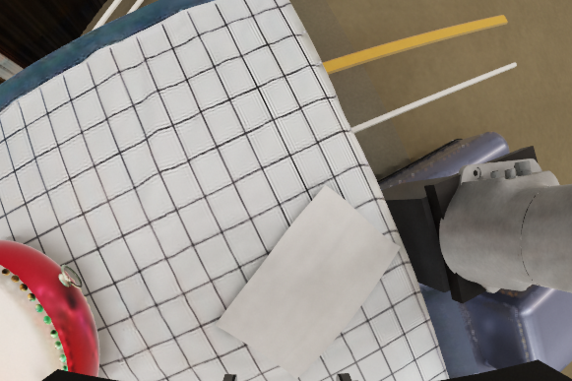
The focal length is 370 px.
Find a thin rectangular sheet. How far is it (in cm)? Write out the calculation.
Pixel: (290, 327)
Opposite edges: (259, 352), (363, 216)
Span in pixels = √((363 - 259)² + (352 - 216)²) = 171 px
Real span ≈ 21.6 cm
Distance from the camera = focal length · real span / span in pixels = 370 · 21.6 / 171 = 46.7 cm
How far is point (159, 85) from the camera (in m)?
0.438
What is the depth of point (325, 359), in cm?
44.3
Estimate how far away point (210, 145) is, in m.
0.441
